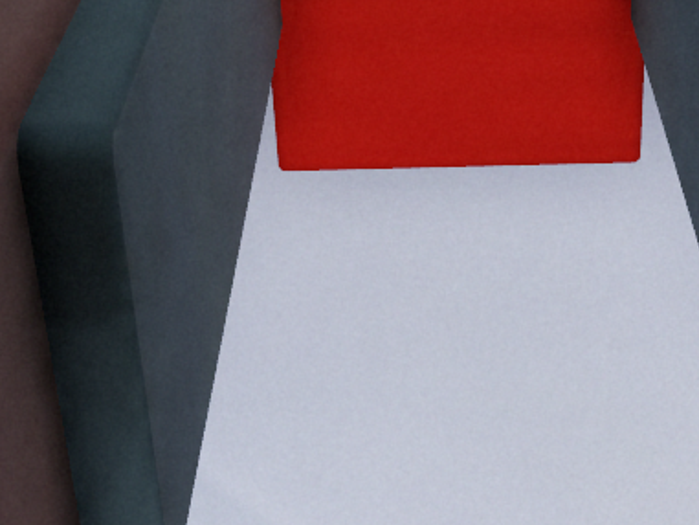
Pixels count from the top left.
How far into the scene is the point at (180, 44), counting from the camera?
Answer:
About 6.8 centimeters
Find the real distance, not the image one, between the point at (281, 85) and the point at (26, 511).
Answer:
About 6.4 centimeters
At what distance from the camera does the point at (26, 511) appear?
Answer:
About 5.3 centimeters
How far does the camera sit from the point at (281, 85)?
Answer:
About 11.4 centimeters
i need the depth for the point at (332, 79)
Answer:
About 11.3 centimeters
